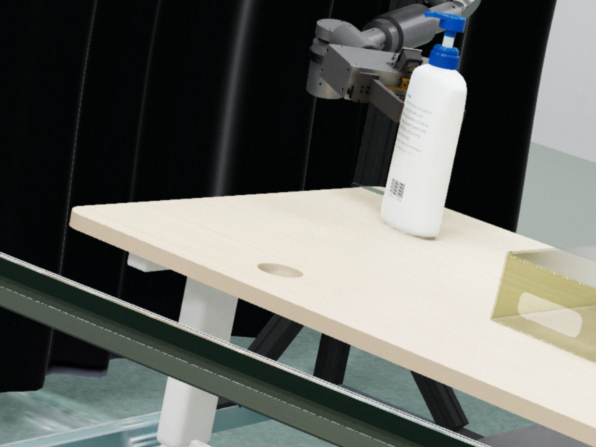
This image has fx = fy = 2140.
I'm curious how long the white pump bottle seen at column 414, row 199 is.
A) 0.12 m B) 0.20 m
B
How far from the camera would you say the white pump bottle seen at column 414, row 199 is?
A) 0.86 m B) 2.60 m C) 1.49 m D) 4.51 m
B
